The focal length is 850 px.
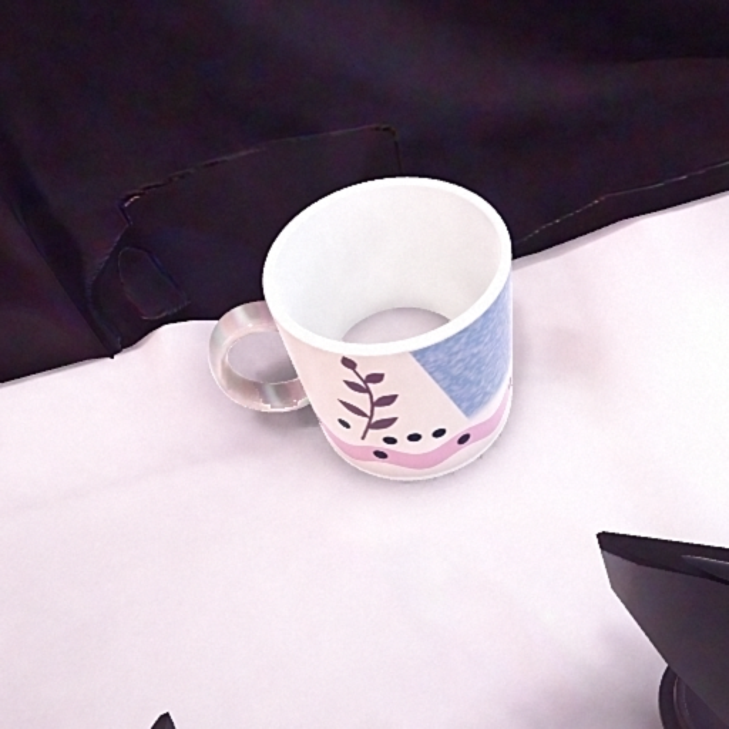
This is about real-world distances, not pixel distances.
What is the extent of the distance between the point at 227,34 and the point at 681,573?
275 millimetres

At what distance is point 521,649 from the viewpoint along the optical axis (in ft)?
0.883

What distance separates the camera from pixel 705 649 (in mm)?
113

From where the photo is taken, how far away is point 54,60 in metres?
0.332

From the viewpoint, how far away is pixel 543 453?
0.318 m

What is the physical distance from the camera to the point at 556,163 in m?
0.366

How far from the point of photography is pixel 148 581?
0.309 metres

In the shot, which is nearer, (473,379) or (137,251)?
(473,379)

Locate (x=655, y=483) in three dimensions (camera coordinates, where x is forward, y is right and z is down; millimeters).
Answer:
(299, 103, 42)

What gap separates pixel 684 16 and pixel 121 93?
0.224 m

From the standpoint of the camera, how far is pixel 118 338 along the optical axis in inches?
14.35

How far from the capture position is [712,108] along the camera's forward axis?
0.366 meters

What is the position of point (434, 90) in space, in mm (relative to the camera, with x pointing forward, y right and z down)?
(341, 28, -110)

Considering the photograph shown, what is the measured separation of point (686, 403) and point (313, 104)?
184 mm

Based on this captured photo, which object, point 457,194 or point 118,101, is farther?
point 118,101

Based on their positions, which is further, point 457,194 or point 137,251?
point 137,251
